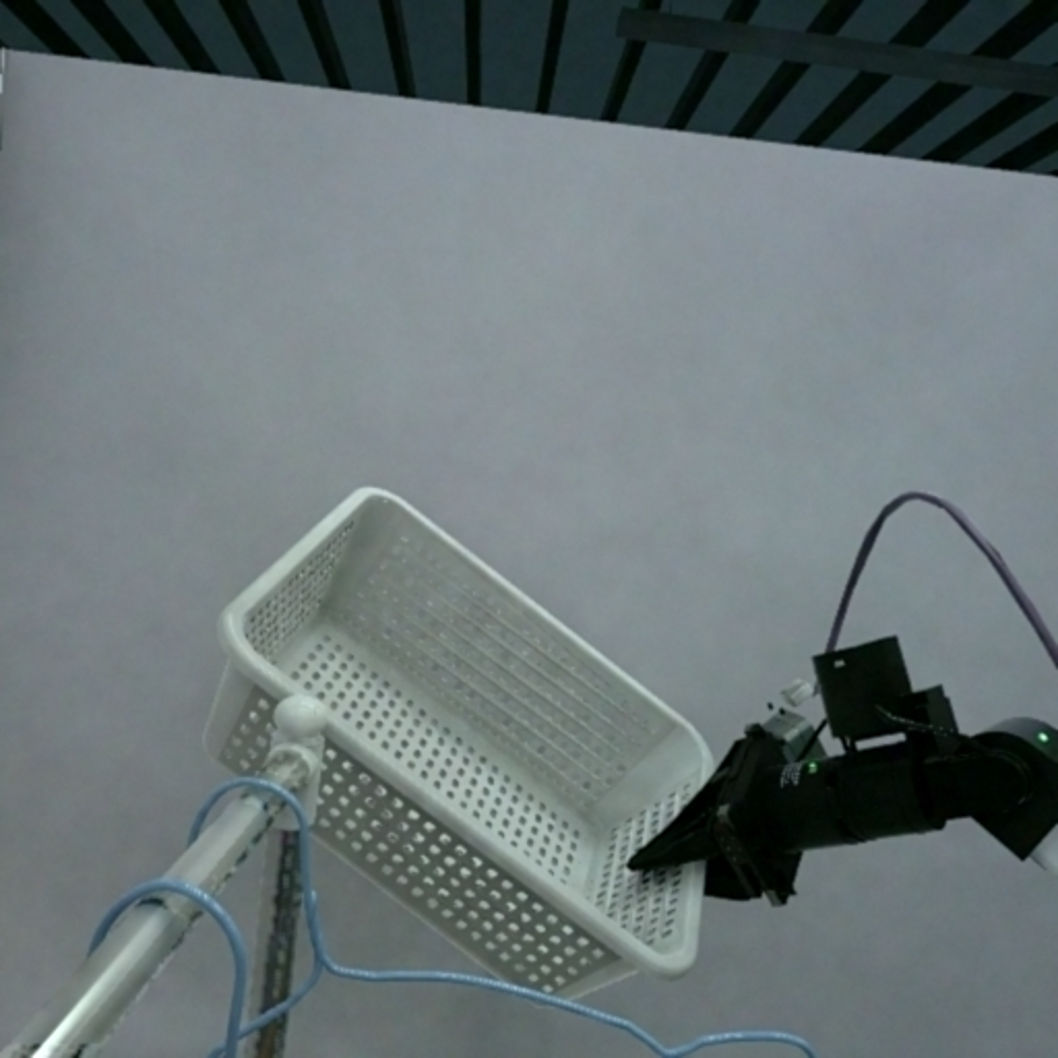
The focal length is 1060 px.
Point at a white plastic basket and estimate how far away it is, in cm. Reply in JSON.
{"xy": [302, 604], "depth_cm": 74.9}
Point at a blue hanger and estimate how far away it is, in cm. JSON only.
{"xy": [747, 1036], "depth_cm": 46.6}
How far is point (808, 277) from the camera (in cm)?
92.3
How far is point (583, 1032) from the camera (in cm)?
95.0
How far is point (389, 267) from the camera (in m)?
0.907
